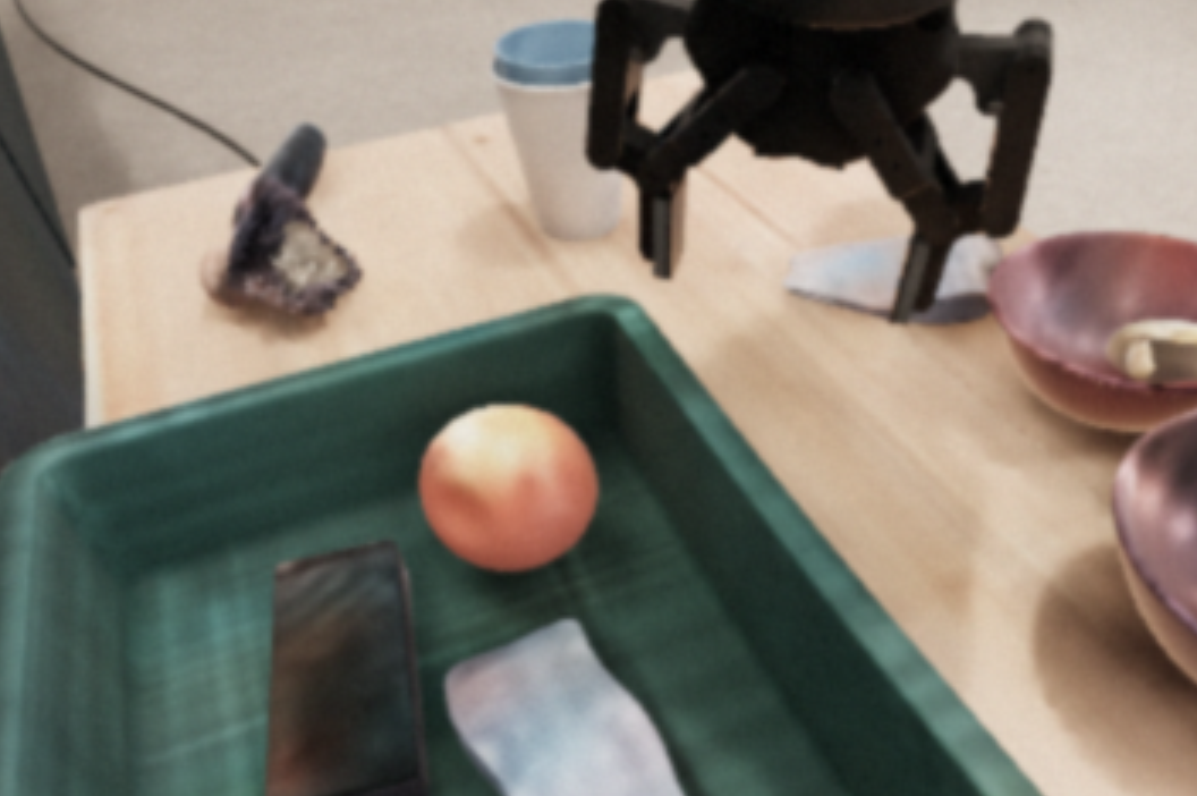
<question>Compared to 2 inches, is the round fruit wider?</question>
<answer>yep</answer>
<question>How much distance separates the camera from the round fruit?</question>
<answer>14.0 inches</answer>
